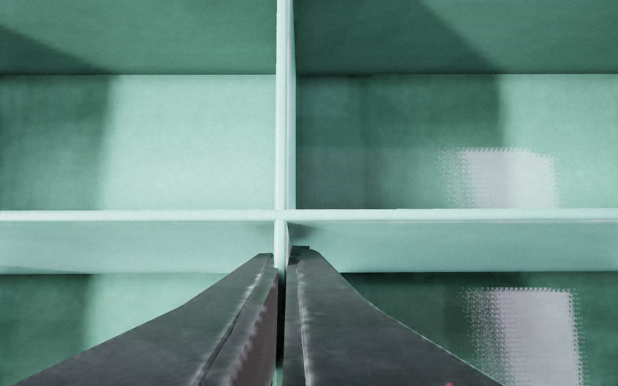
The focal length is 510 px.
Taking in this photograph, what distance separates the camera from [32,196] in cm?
14.1

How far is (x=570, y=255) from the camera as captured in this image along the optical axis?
0.107m

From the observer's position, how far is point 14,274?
0.446ft

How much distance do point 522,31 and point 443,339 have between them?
81 mm

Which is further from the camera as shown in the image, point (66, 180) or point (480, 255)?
point (66, 180)

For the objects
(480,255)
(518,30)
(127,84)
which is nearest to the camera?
(480,255)

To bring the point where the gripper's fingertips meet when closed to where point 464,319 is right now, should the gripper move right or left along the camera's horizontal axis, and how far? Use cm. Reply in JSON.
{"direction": "right", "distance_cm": 4.4}

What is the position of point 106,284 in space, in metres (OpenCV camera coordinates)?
(-0.053, 0.024, 0.135)

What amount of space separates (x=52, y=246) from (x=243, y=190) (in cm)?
5.8

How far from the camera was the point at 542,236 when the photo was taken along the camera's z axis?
8.4 cm

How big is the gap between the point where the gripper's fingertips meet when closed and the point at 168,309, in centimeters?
5.8

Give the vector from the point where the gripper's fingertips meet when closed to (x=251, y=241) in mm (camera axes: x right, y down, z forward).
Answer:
(-6, -8, 0)

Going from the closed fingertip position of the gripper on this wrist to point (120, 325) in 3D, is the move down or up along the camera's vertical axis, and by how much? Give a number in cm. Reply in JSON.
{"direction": "down", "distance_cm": 1.8}

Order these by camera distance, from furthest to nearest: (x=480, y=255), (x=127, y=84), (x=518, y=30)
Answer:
(x=127, y=84), (x=518, y=30), (x=480, y=255)

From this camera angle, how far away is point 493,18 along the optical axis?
12.5 cm

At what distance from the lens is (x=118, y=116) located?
148 millimetres

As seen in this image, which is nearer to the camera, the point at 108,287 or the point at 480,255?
the point at 480,255

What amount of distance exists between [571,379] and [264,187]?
9.4 cm

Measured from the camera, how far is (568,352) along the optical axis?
132 mm

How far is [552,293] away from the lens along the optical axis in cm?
13.5

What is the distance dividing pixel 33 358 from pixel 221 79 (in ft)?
0.295

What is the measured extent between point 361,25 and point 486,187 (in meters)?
0.056

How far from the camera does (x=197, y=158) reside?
0.474 ft

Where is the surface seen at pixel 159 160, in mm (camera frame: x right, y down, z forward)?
(-42, -9, 144)

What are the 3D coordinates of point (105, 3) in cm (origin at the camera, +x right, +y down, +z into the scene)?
(-4.7, -4.4, 11.8)

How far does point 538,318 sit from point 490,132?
0.173 ft
